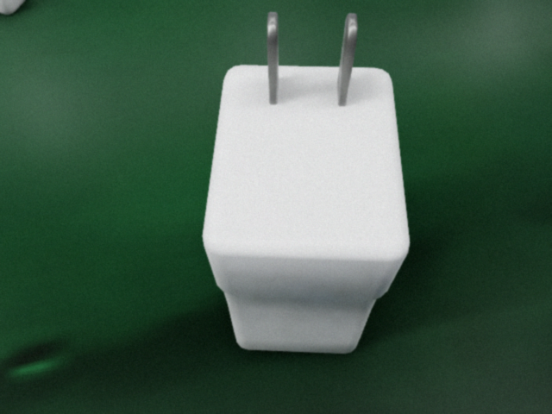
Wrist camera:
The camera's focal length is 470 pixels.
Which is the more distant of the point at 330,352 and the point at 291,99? point at 330,352
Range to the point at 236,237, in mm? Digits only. 73
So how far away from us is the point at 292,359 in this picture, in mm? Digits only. 126
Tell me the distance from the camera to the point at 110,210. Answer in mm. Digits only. 150
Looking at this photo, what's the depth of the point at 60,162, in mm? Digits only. 160
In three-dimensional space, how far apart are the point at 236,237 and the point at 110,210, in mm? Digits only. 89
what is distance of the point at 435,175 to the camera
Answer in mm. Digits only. 155
